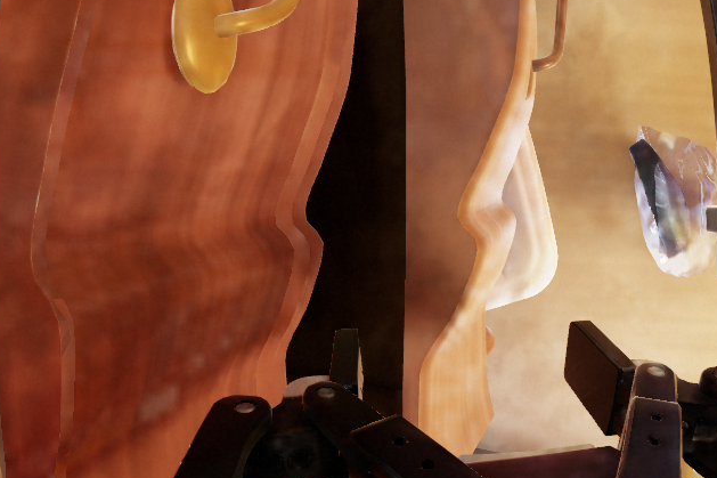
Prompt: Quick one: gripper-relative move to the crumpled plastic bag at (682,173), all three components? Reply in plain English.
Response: Approximately 10.7 in to the right, 1.3 in up and 11.1 in forward.

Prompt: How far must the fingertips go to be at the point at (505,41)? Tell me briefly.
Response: Estimated at 3.9 in.

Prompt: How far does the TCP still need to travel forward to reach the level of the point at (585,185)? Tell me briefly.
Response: 14.0 in in the pointing direction.

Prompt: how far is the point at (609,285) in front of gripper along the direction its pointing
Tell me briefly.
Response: Roughly 13.1 in ahead of the tips.

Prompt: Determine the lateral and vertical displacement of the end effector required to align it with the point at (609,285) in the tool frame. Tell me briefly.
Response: It's 9.0 in to the right and 3.8 in down.

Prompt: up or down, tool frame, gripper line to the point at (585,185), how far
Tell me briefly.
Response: Target offset 0.3 in up.

